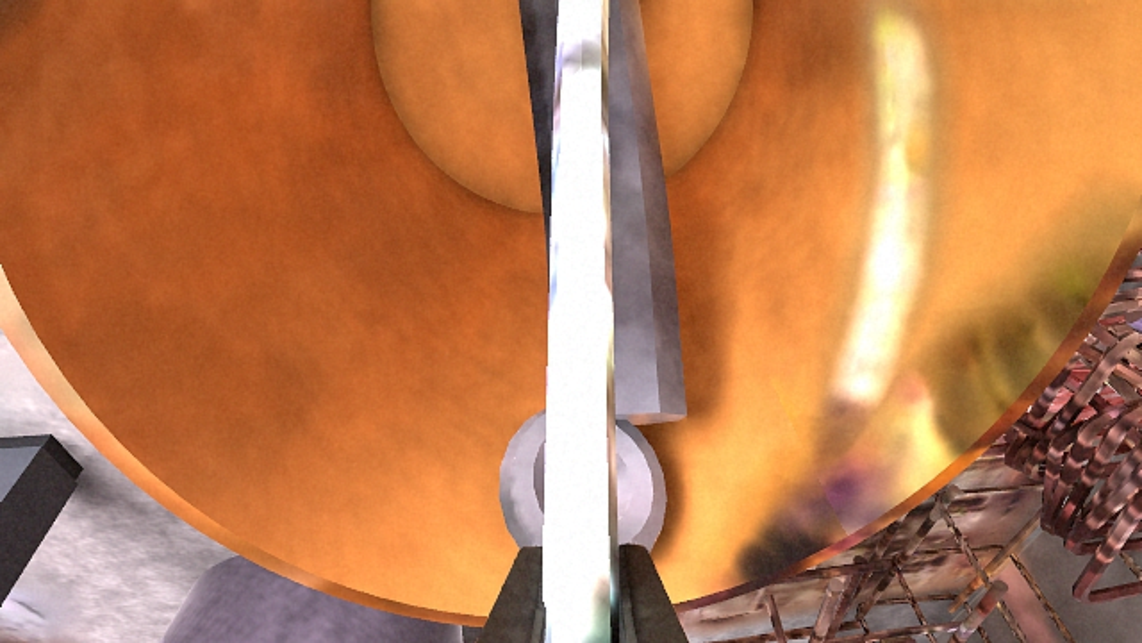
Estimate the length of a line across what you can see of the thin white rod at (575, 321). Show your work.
Actual size ≈ 1.0 cm
Endpoints: (548, 321), (613, 321)
Size in pixels = 613 - 548 = 65 px
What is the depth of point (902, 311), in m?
0.166
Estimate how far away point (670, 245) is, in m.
0.189
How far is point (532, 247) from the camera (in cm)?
28.0
